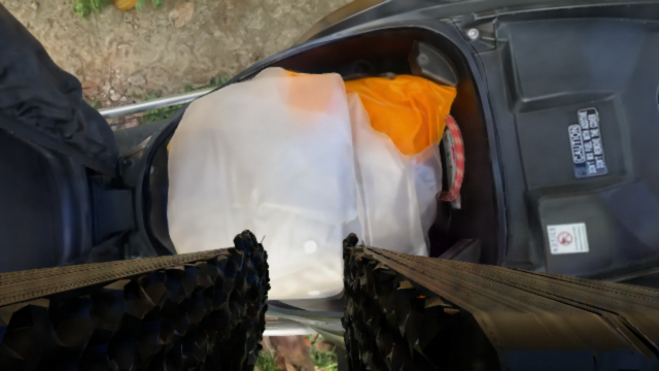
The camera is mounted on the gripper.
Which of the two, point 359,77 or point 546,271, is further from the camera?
point 359,77
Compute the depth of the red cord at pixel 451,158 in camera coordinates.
49.4 centimetres
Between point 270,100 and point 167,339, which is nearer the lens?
point 167,339
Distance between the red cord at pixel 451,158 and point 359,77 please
15.2 centimetres
